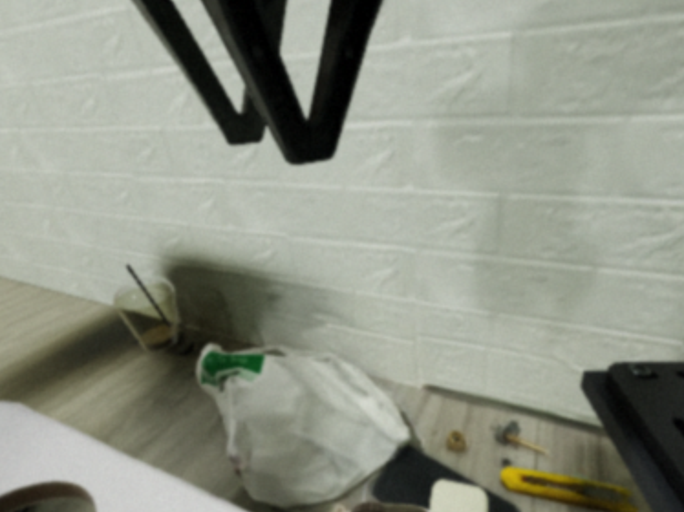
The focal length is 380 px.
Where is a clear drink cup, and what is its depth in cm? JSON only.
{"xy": [141, 304], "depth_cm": 63.9}
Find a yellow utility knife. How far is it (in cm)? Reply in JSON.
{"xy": [551, 487], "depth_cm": 41.8}
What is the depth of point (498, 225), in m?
0.430
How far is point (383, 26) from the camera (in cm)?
39.0
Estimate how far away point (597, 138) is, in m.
0.360
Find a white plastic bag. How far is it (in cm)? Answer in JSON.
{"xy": [286, 450], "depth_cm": 42.3}
